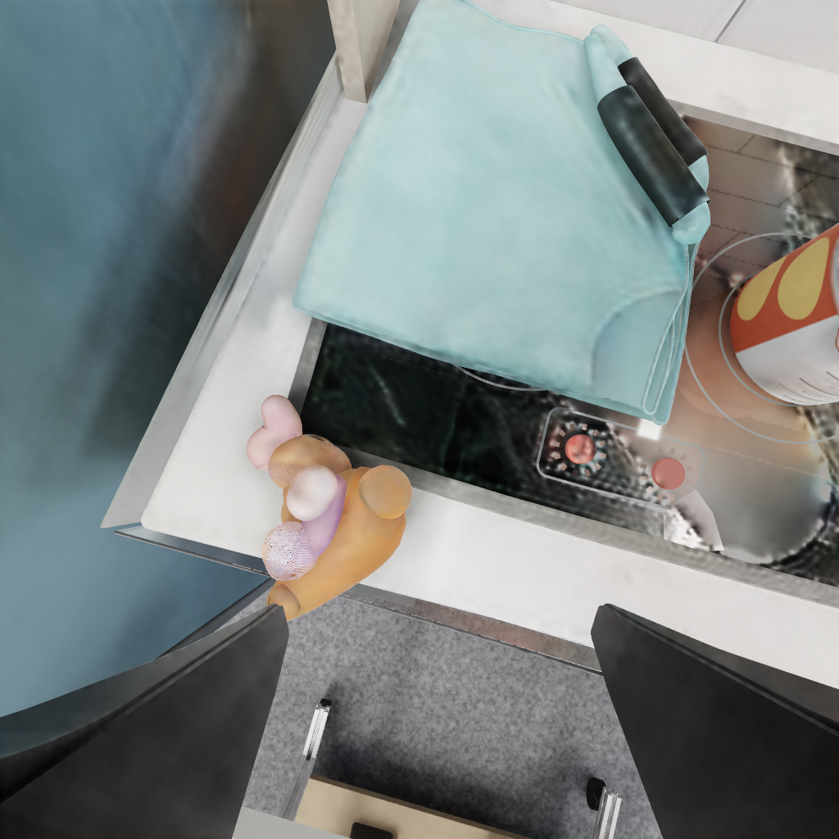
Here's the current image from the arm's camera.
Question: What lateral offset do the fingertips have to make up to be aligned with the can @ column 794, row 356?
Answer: 131 mm to the right

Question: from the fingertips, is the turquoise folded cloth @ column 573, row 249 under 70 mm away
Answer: No

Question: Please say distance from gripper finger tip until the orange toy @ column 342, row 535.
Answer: Approximately 62 mm

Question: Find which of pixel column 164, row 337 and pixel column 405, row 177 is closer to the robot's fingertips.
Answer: Pixel column 405, row 177

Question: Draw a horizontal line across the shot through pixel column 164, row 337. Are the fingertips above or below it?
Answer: Below

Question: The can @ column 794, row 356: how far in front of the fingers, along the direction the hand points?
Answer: Approximately 90 mm

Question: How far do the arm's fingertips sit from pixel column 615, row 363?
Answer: Approximately 128 mm

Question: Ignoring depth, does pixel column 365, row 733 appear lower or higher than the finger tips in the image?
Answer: Lower

